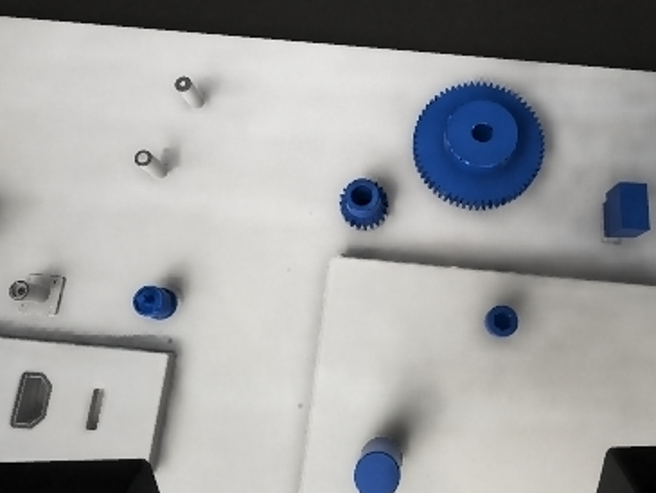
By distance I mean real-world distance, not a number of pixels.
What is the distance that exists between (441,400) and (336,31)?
193 millimetres

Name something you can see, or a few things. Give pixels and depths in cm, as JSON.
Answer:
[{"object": "small blue gear", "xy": [353, 193], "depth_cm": 24.8}, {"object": "blue cylinder peg", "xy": [371, 468], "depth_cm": 19.4}, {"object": "blue rectangular block", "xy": [619, 211], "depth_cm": 22.5}, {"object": "large blue gear", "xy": [504, 153], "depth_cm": 24.0}, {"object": "small blue stepped cylinder", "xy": [162, 297], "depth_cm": 25.2}]

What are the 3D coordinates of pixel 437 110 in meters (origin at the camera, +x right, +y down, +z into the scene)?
(0.053, -0.065, 0.259)

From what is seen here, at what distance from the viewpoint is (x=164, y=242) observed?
0.273 metres

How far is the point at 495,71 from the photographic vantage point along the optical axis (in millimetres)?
270

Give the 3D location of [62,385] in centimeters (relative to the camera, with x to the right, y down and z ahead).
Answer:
(-11.1, 5.9, 25.7)

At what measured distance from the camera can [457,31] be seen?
28.4 cm

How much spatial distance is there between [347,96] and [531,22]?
0.350 feet

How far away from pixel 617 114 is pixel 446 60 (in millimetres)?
89

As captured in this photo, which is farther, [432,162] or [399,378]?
[432,162]

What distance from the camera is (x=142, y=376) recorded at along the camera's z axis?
0.831 feet

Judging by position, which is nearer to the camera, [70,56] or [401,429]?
[401,429]

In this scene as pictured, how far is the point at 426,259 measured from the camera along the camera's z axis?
255mm

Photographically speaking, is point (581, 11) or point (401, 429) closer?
point (401, 429)

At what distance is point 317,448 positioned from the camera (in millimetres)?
232

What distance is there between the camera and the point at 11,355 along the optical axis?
262 mm

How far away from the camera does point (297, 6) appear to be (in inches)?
11.73

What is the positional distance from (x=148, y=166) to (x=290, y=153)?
6.4 centimetres
